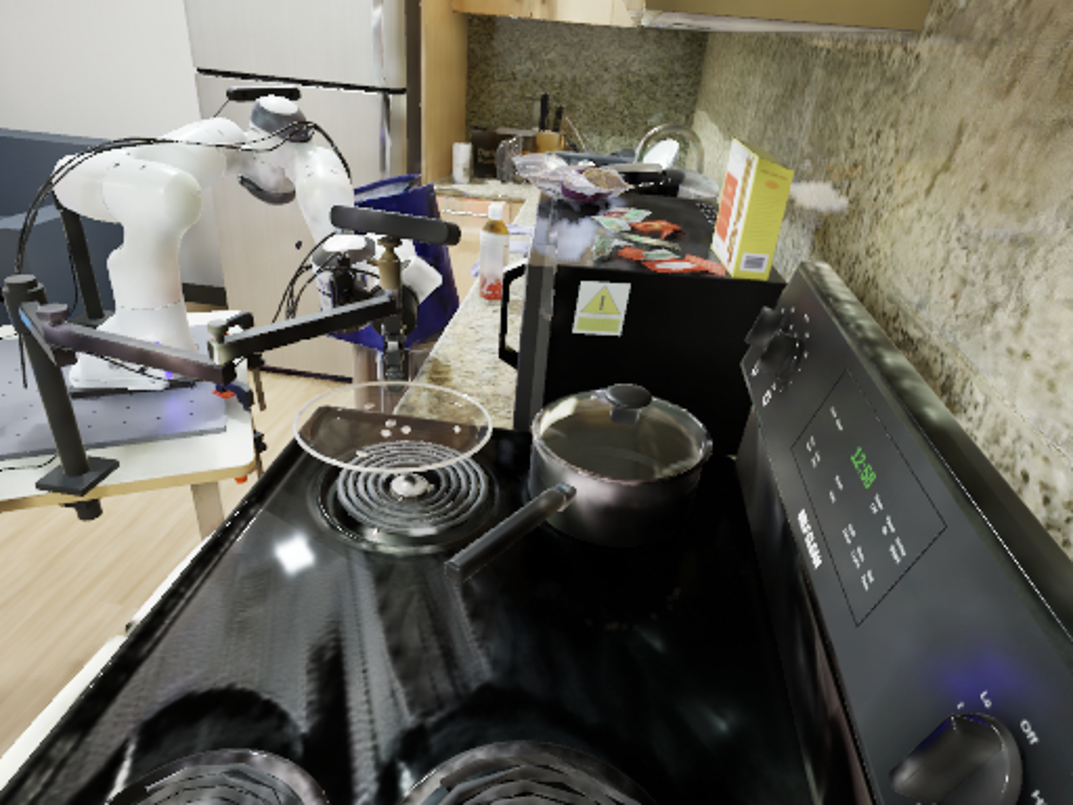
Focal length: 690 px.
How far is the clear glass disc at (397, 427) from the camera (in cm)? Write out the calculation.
Real size ≈ 25.6 cm
Endpoints: (293, 427), (492, 427)
Size in the image = 492 − 293 = 199 px
Distance = focal length × real size / size in the image = 690 × 25.6 / 199 = 88.8 cm
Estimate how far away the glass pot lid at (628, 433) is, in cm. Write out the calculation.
Real size ≈ 19.9 cm
Endpoints: (534, 433), (707, 433)
Size in the image = 707 − 534 = 173 px
Distance = focal length × real size / size in the image = 690 × 19.9 / 173 = 79.4 cm
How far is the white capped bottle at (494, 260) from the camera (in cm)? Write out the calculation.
Real size ≈ 17.4 cm
Endpoints: (493, 299), (496, 220)
Size in the image = √((496 − 493)² + (299 − 220)²) = 79 px
Distance = focal length × real size / size in the image = 690 × 17.4 / 79 = 152.0 cm
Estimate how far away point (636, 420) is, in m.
0.762
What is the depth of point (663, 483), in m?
0.701
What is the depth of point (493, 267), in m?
1.520
